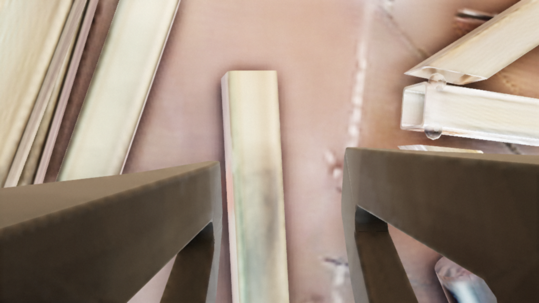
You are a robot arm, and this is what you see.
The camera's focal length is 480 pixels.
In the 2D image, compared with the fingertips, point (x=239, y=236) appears lower.
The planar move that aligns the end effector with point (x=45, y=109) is 5 cm to the left and 1 cm up.
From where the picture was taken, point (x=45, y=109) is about 10 cm away.
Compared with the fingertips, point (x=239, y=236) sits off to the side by 1 cm to the left.
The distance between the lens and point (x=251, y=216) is 11 cm.
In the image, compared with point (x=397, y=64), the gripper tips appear lower.
